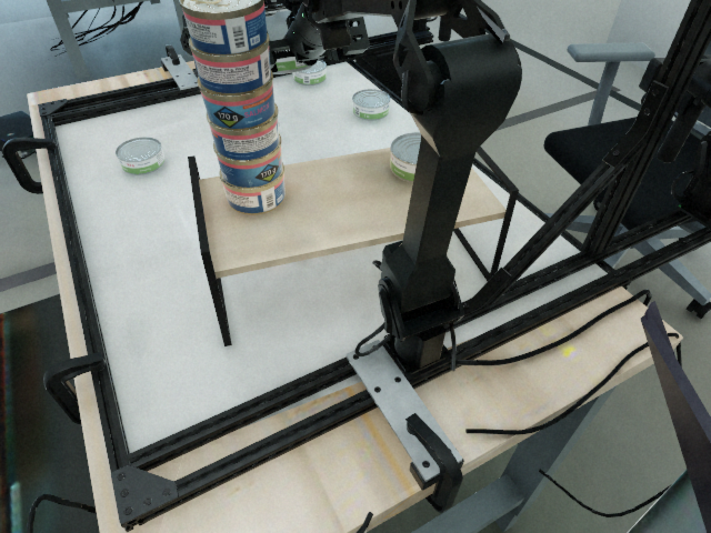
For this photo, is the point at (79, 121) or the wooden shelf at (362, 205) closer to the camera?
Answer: wooden shelf at (362, 205)
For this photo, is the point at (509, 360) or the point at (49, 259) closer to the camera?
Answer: point at (509, 360)
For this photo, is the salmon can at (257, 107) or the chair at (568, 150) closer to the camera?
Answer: salmon can
